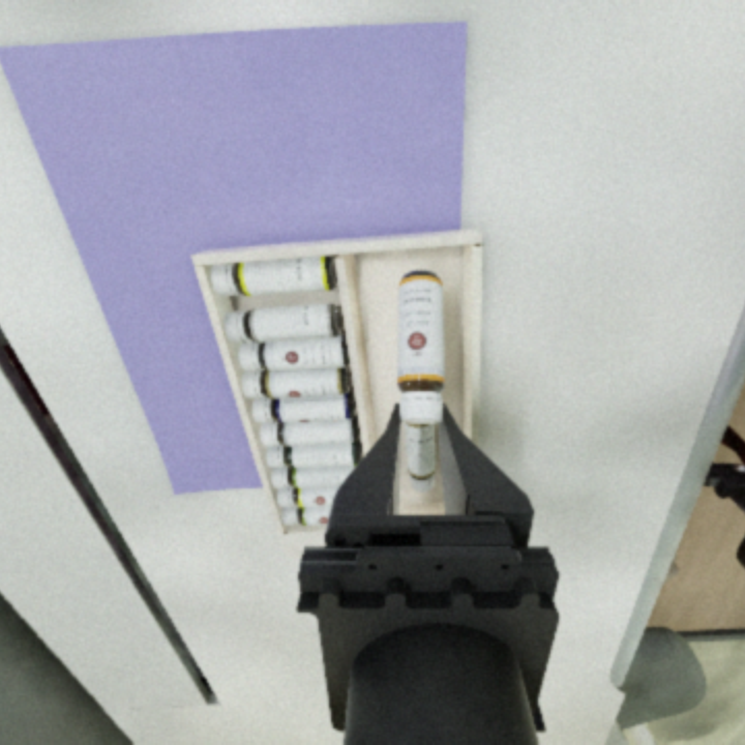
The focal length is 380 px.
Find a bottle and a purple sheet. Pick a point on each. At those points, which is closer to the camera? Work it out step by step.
Bottle: pixel (416, 361), depth ~ 18.7 cm
Purple sheet: pixel (381, 118), depth ~ 22.7 cm
Compare the depths: 18.7 < 22.7
Closer to the camera: bottle
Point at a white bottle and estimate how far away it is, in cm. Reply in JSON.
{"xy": [416, 462], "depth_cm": 31.8}
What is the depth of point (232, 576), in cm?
42.5
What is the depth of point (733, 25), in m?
0.212
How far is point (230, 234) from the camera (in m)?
0.256
